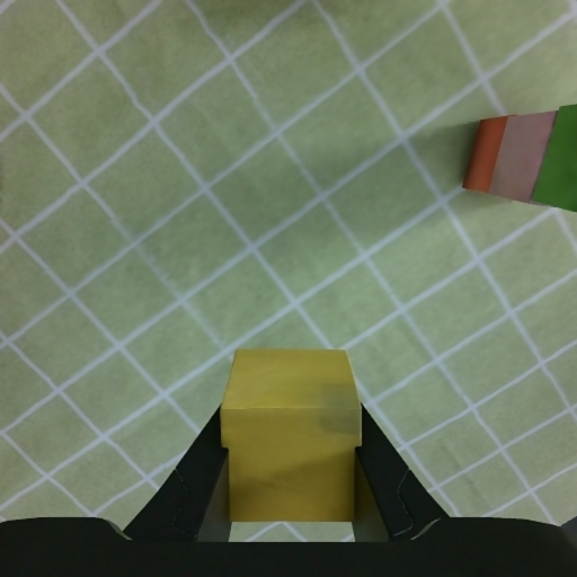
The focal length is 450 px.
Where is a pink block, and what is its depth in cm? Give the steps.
Location: (535, 140)
Edges: (518, 201), (526, 114)
Size in pixels = √((526 - 518)² + (201 - 114)²) = 87 px
Real size ≈ 3.5 cm
Depth = focal length · real size / size in pixels = 450 · 3.5 / 87 = 18.1 cm
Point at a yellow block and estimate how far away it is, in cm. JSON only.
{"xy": [314, 414], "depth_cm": 10.8}
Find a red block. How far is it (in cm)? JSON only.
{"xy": [479, 177], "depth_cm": 21.4}
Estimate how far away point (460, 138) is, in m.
0.227
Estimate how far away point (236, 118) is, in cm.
22.1
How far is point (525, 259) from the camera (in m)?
0.246
